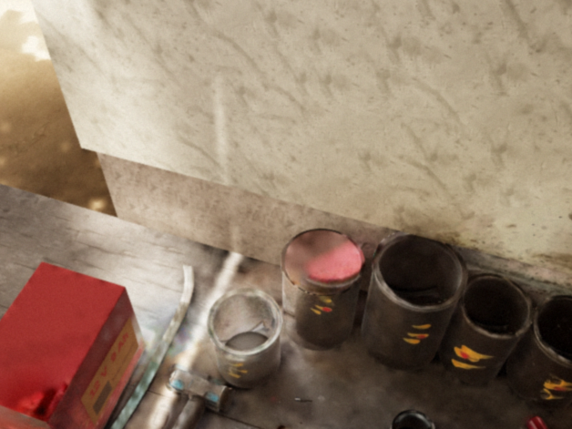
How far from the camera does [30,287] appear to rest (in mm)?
803

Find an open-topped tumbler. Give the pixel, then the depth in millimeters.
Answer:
(258,311), 900 millimeters

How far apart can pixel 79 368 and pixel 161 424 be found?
18.2 cm

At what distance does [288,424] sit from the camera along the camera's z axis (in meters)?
0.86

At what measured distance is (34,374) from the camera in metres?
0.73

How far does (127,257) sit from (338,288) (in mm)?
418

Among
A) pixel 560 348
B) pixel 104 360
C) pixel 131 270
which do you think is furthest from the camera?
pixel 131 270

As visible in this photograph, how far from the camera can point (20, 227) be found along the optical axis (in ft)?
3.54

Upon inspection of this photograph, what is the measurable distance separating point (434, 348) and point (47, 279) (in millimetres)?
549

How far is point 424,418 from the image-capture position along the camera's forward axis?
2.711ft

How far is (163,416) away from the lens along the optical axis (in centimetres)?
86.7

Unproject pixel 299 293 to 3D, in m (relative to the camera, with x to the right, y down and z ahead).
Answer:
(0.018, 0.107, 0.825)

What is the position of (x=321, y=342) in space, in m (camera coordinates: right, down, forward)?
(0.052, 0.190, 0.911)

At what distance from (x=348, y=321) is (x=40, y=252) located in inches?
21.48

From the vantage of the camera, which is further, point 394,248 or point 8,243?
point 8,243

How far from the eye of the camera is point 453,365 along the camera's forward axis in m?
0.90

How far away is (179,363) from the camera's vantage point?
3.015ft

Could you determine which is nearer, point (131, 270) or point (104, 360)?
point (104, 360)

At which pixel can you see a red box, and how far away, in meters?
(70,393), 0.729 meters

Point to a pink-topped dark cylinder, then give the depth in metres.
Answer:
[317,268], 0.823 metres
